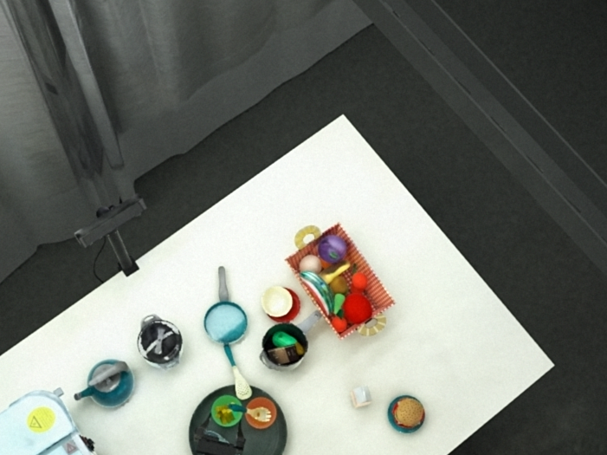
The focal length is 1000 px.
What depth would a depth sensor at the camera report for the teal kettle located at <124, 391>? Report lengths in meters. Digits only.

2.52

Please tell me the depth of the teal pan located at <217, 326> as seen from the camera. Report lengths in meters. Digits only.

2.64

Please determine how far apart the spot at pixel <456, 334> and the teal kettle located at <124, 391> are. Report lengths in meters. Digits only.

0.89

